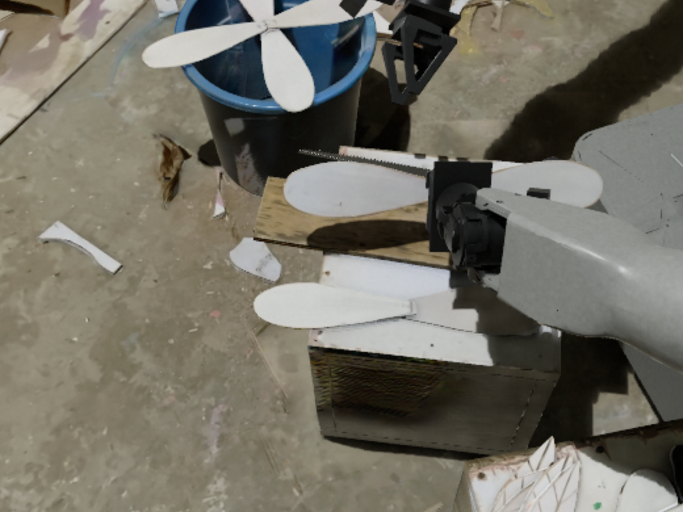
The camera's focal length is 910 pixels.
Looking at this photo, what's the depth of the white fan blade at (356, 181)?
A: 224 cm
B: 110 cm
B
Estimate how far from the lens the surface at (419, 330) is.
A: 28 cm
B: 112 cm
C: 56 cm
B
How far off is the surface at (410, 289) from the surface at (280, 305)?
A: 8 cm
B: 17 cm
B
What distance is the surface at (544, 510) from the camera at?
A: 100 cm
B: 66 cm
A
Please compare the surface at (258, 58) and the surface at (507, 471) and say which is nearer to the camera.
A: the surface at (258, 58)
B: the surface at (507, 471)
B
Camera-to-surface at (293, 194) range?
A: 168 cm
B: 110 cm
B
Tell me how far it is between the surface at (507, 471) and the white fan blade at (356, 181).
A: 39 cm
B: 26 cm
A
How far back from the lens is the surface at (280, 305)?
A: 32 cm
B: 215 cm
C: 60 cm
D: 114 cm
D
